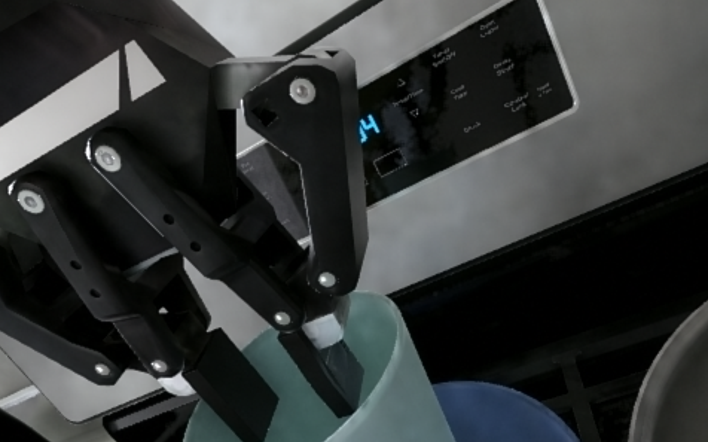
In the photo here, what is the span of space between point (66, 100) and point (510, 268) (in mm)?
289

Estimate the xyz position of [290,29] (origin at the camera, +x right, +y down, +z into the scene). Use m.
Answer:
(-0.045, -0.147, 0.424)

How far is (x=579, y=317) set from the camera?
340 mm

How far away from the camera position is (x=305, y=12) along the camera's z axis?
41.7 centimetres

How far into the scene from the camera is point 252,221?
14.3 cm

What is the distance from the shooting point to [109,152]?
0.12 meters

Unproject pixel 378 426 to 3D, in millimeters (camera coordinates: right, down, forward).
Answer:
(8, 62, 139)

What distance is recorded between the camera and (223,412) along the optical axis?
162mm

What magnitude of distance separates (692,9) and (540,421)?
22.3 centimetres

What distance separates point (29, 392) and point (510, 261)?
0.70 metres

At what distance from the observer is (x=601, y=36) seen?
0.873ft

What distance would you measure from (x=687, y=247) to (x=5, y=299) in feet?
1.18

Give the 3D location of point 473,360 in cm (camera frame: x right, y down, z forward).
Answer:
(9.8, 11.4, 37.2)

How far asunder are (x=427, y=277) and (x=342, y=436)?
20.9 centimetres

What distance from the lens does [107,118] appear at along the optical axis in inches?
4.86

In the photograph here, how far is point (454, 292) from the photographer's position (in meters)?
0.36

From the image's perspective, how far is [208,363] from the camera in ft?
0.53
